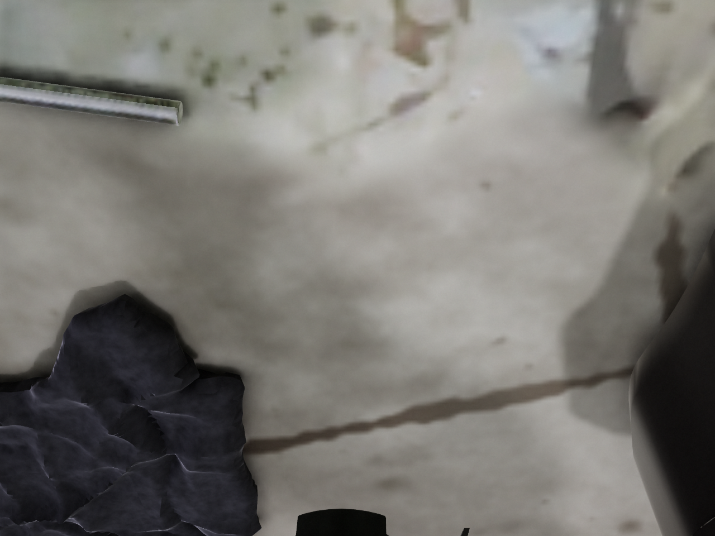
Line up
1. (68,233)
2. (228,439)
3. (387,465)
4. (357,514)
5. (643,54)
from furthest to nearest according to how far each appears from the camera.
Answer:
(387,465), (228,439), (68,233), (643,54), (357,514)

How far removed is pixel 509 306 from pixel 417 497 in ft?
0.378

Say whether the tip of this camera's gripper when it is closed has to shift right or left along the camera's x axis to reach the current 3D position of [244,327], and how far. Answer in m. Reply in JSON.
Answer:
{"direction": "left", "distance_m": 0.044}

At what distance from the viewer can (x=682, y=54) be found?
227 millimetres

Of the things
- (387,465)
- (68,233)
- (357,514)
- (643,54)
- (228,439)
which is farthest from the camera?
(387,465)

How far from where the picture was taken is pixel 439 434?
31.4 cm

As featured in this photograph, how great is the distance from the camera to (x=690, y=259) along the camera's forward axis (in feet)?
0.877

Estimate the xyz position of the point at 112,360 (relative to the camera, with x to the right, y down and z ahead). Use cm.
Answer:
(-9.4, 3.6, 26.9)

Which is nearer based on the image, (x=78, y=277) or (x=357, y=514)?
(x=357, y=514)

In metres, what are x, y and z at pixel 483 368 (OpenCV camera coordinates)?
(0.053, 0.042, 0.294)

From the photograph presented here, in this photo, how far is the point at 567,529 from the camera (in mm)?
348

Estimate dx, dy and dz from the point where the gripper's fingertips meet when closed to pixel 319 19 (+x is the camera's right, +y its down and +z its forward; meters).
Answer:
(-0.010, -0.123, 0.124)

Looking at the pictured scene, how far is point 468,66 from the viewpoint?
0.752 feet

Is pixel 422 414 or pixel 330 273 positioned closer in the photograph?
pixel 330 273

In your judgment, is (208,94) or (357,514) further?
(208,94)

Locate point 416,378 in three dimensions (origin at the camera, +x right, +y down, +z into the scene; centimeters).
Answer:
(2.5, 4.7, 29.7)

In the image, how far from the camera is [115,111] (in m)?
0.228

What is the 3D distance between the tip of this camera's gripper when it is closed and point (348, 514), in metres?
0.015

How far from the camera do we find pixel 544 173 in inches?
9.79

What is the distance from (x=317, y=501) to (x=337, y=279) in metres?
0.126

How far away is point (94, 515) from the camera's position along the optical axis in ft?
1.046

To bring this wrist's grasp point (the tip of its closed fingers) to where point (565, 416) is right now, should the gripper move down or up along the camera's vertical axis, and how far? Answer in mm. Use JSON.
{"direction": "down", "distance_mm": 22}

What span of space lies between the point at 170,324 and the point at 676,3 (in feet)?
0.697

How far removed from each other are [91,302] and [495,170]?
16.4 centimetres

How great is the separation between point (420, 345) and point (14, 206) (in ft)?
0.537

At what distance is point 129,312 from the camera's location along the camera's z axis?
10.29 inches

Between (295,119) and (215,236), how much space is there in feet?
0.182
